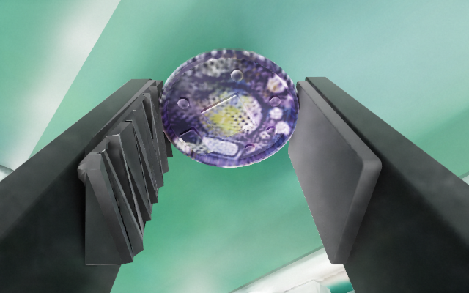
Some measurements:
I'd like the distance from the camera to the round purple disc at (203, 118). Measure in cm.
7.9 centimetres
How wide is the round purple disc at (203, 118) from the gripper's point of view (cm)?
4.2 centimetres
